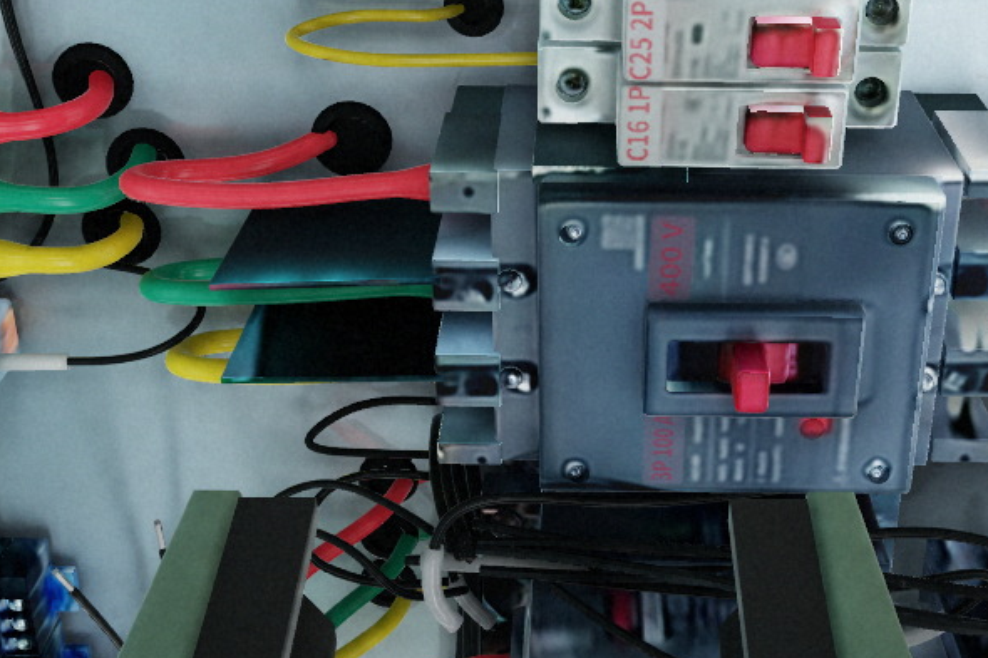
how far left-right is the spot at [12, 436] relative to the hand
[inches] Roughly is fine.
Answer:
left 6 inches
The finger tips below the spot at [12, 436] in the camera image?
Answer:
yes
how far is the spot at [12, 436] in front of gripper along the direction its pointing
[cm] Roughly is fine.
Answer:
20 centimetres
